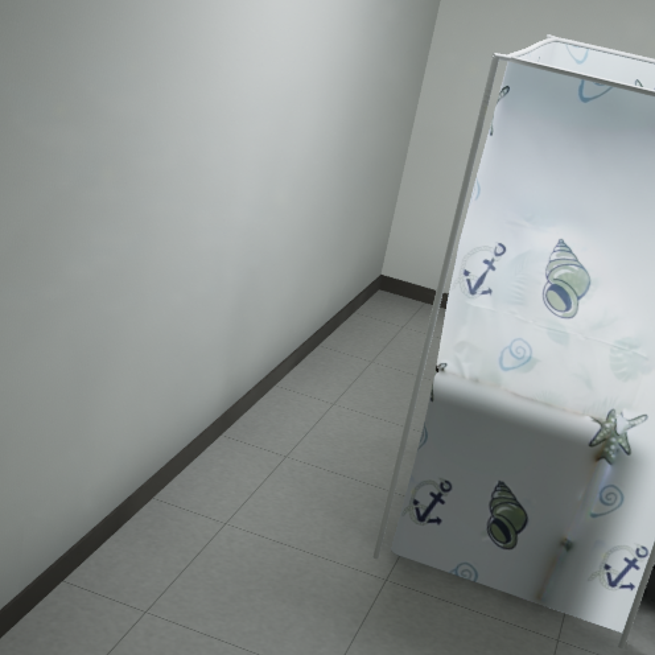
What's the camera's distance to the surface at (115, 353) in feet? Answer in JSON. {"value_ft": 11.0}
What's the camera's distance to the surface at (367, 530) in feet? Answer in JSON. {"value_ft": 13.2}
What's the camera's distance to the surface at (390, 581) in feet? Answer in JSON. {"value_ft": 12.3}
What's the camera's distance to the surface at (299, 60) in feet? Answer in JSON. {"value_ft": 13.6}
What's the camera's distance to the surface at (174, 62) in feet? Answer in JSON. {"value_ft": 10.4}
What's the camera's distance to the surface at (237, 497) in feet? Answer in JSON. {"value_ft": 13.4}
